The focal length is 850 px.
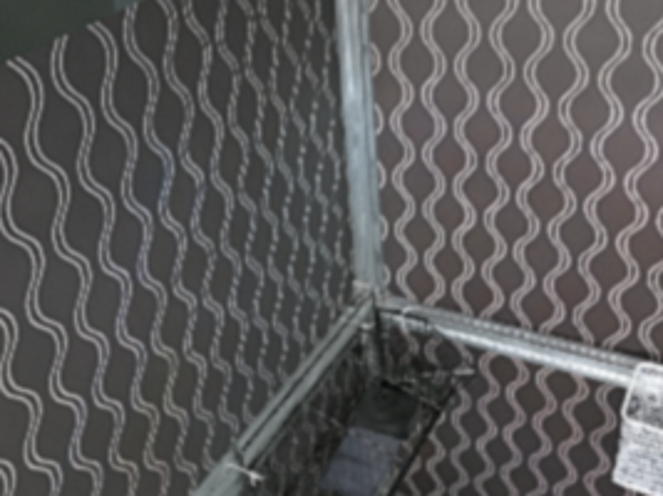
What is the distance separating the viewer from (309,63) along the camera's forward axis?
973mm

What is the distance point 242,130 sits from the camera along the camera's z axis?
0.863 meters

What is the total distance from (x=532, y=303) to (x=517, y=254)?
0.076m

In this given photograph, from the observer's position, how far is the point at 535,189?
1050 millimetres

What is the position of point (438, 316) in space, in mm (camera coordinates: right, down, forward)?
(146, 94, 1173)

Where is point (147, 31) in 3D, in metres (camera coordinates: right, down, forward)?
(-0.154, -0.181, 0.707)

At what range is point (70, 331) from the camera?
2.278 ft

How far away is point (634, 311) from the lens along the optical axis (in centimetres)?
106.8

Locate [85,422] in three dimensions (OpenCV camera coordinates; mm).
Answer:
(-217, 154, 740)

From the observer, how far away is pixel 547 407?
3.968 ft

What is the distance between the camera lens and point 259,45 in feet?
2.842

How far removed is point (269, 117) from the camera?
909 mm

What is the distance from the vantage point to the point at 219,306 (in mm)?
897
